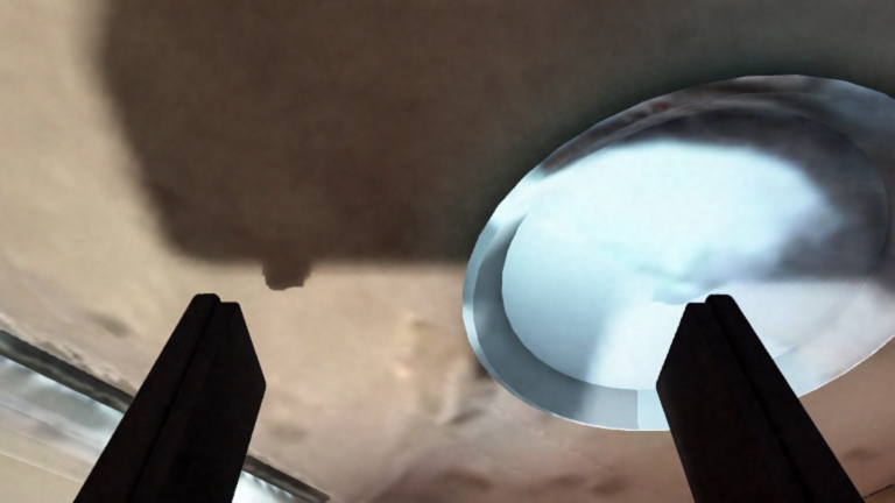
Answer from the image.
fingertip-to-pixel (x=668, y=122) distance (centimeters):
5
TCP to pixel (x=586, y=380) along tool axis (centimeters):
2
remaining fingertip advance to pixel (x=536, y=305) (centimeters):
2
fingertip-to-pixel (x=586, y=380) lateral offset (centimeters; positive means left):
-3
